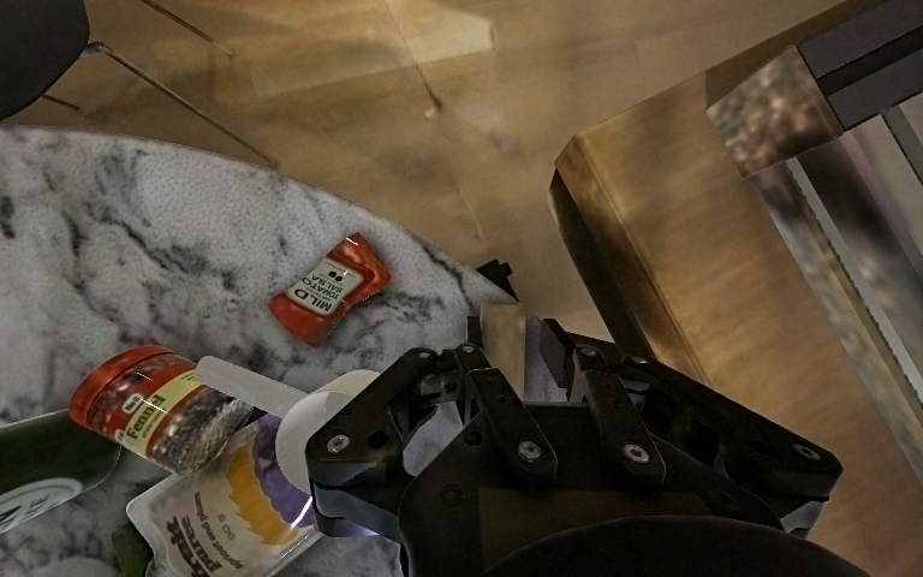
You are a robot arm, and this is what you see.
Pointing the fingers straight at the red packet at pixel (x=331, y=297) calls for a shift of 0.10 m to the left and 0.02 m up.
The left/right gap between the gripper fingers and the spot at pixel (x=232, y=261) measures 0.17 m to the left.
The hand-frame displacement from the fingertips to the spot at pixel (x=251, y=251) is 0.16 m to the left, 0.04 m up and 0.02 m forward.
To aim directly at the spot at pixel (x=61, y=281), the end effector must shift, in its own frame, up.
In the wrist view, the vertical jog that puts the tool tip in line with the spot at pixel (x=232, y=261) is 0.04 m up.
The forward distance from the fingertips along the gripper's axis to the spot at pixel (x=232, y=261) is 0.02 m.
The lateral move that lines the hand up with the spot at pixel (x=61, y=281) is 0.27 m to the left.
